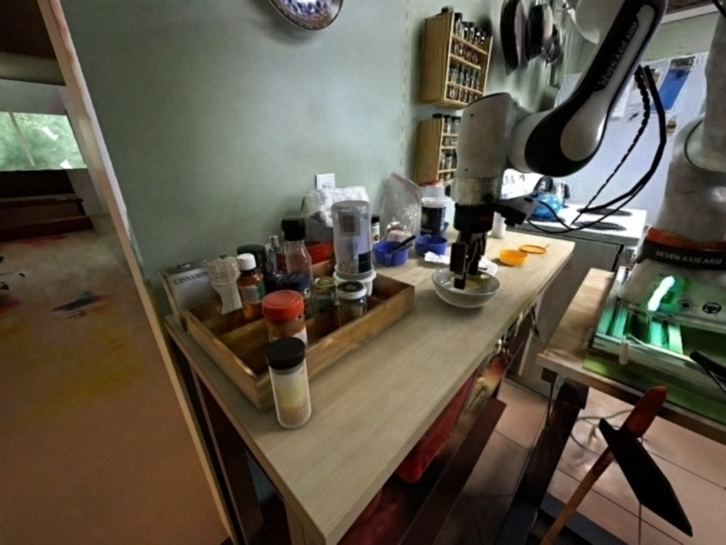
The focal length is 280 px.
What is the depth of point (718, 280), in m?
0.52
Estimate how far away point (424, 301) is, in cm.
63.3
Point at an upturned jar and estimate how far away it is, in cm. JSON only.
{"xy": [356, 251], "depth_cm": 56.1}
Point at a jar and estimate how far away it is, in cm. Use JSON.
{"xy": [287, 359], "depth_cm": 30.1}
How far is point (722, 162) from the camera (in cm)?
45.2
